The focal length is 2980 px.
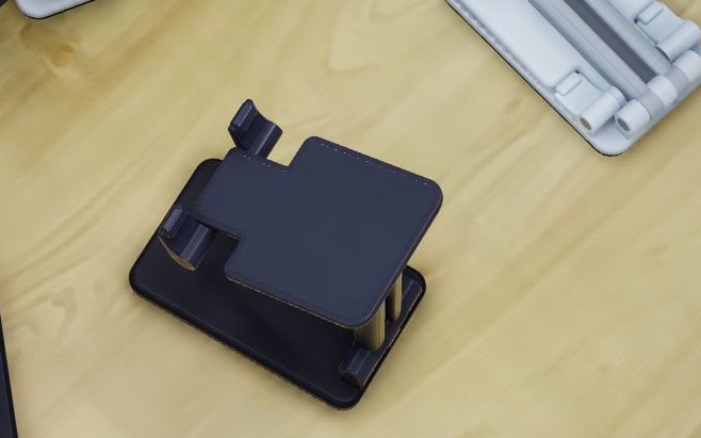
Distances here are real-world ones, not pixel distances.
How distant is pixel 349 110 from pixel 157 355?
0.448 feet

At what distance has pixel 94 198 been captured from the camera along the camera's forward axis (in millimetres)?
1263

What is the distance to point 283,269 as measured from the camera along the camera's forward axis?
114.3cm

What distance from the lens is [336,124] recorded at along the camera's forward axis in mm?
1277

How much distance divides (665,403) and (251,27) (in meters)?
0.241

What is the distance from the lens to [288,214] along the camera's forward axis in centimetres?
115.5

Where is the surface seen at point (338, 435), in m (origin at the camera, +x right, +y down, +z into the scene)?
(-0.005, 0.089, 1.232)

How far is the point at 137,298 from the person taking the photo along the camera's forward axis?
1.249m

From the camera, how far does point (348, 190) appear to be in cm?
115.1

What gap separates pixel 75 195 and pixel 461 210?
0.164 metres

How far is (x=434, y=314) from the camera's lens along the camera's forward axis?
125.0 cm

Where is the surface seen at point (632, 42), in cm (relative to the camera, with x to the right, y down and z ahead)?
(12.0, -7.5, 126.6)

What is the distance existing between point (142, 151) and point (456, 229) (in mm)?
138

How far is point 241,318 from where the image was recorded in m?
1.237
